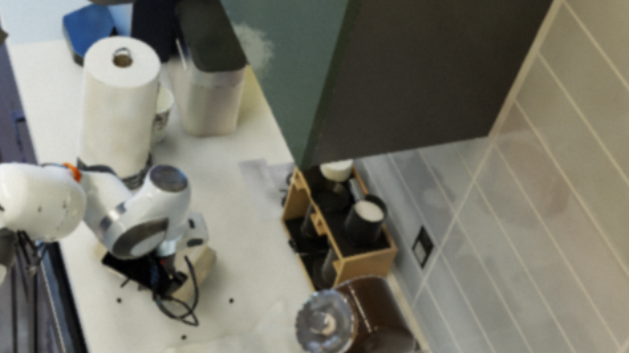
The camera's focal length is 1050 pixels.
So how far away from us is the spot at pixel column 315, row 185 in this picture (m)?
2.12
Could you estimate how far the black canister at column 356, row 236 is from the camera (m)?
2.04
Looking at this photo, is the countertop trash can at column 197, row 36 or the dark brown jar at column 380, row 344 farther from where the picture was taken?
countertop trash can
So how far away from us is the spot at pixel column 92, row 238 in this picture (m)?
2.18
Quick check: how far is the spot at pixel column 358, row 28 from the dark brown jar at column 380, row 344 (m)?
0.76
